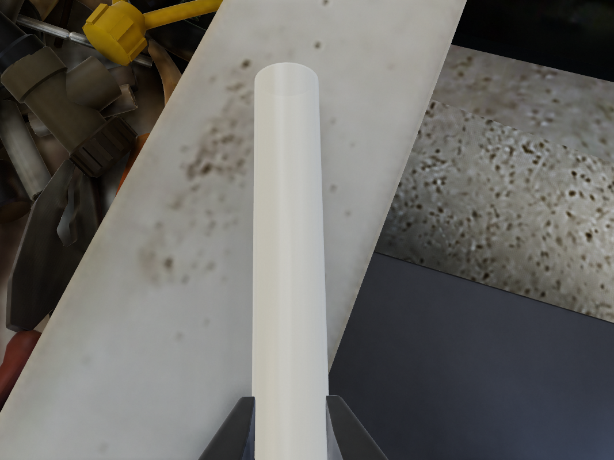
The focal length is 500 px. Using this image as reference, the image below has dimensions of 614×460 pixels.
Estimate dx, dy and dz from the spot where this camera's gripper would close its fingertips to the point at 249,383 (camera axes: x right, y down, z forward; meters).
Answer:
(-0.010, -0.004, 0.011)

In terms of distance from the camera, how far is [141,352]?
0.388ft

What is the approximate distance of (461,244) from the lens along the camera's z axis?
0.826 m

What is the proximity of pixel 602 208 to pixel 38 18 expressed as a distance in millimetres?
867

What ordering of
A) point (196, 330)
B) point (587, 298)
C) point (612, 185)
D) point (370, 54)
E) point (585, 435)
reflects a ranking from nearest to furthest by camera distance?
point (196, 330)
point (370, 54)
point (585, 435)
point (587, 298)
point (612, 185)

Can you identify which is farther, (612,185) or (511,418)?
(612,185)

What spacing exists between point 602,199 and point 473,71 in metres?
0.314

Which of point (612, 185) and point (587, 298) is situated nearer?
point (587, 298)

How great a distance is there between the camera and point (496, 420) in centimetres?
51.7

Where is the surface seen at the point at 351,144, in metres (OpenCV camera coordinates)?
(0.012, -0.023, 0.136)

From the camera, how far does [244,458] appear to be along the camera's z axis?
0.080m

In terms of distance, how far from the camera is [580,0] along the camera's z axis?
55.5 cm

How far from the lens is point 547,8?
0.551m

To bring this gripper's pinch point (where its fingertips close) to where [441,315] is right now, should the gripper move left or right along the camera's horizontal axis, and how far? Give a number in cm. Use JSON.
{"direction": "right", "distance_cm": 14.8}

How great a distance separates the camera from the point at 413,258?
32.13 inches

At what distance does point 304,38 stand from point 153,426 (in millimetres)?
110

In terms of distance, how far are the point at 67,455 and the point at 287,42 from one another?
0.120 m

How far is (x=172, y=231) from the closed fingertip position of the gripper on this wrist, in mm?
54

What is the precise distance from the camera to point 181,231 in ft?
0.418

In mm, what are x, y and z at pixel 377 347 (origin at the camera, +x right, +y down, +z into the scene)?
(74, 124, 534)

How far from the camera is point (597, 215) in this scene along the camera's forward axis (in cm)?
84.9

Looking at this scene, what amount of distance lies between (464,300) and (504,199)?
36.4 cm

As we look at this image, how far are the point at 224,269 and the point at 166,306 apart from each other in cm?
1.7

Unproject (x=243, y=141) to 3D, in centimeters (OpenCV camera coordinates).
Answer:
(-1.7, -2.4, 13.5)

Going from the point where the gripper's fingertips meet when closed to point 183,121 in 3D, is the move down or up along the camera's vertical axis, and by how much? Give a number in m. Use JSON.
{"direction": "up", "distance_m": 0.070}

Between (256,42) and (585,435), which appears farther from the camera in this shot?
(585,435)

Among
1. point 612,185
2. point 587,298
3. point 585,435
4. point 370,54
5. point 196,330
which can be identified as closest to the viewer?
point 196,330
